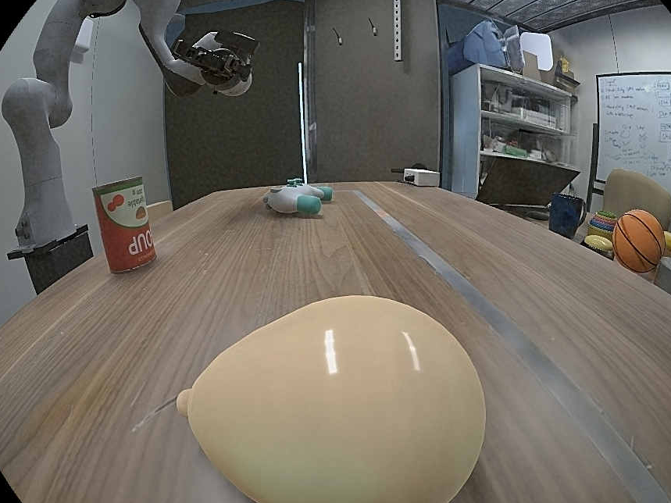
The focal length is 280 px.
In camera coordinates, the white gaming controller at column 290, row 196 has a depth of 451 mm.
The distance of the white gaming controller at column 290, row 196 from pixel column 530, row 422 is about 432 mm.
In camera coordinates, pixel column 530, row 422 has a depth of 85 mm.
